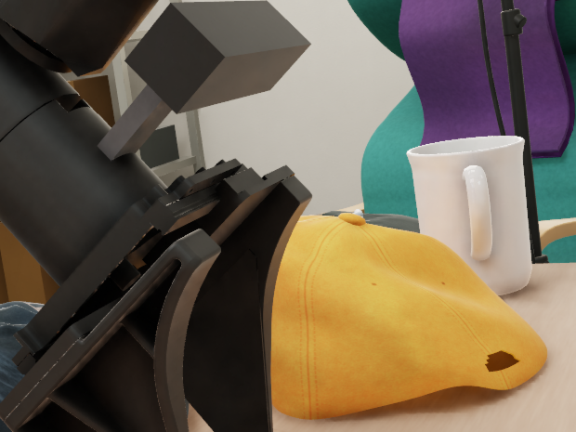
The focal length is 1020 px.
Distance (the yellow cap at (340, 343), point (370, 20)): 1843 millimetres
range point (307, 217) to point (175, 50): 273 millimetres
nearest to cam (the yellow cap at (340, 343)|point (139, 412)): point (139, 412)
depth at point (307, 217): 586 millimetres
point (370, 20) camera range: 2283 millimetres
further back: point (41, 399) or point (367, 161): point (367, 161)
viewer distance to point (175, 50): 322 millimetres
